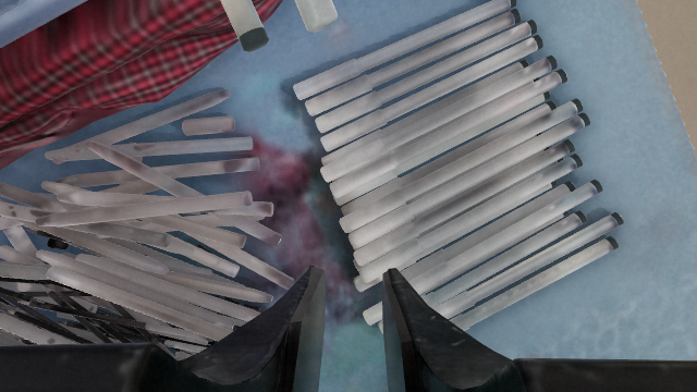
<question>The finished pen located at (592, 250) is how far from the camera?
Options: 0.175m | 0.271m | 0.113m | 0.073m</question>
<answer>0.271m</answer>
<question>I want the one farther from the camera, pixel (248, 23) or pixel (463, 267).
Options: pixel (463, 267) | pixel (248, 23)</question>
<answer>pixel (463, 267)</answer>
<question>Depth reading at the stacked pen located at (379, 268)?
Options: 0.445m | 0.272m | 0.101m | 0.166m</question>
<answer>0.272m</answer>
<question>In this picture, how far from the camera is the heaped barrel located at (133, 169)?
Options: 0.132m | 0.516m | 0.261m | 0.067m</question>
<answer>0.261m</answer>
<question>What's the z-distance of pixel (500, 97) from the camera?
Options: 0.563m | 0.263m | 1.204m | 0.123m</question>
<answer>0.263m</answer>
<question>Give me the range from the camera to pixel (559, 213).
Options: 0.079m | 0.263m | 0.144m | 0.480m</question>
<answer>0.263m</answer>
